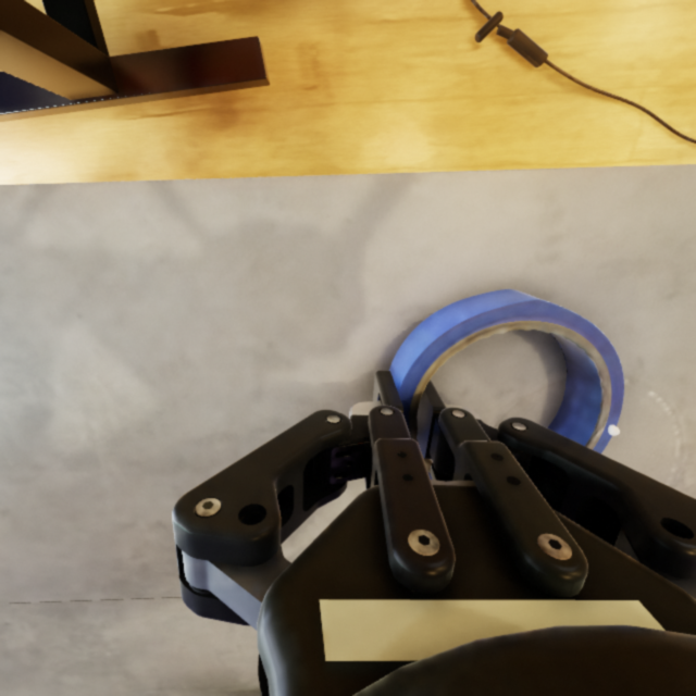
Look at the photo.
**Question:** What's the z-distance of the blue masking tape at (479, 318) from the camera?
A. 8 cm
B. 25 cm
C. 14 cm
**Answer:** C

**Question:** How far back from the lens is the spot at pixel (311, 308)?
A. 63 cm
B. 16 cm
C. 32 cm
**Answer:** B

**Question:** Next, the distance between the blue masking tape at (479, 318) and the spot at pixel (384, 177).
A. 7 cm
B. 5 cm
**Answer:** A

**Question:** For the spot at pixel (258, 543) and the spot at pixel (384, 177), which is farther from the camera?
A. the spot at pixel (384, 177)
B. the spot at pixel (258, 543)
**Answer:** A

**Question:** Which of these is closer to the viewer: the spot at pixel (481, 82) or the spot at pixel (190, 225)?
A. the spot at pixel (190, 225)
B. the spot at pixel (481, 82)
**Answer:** A

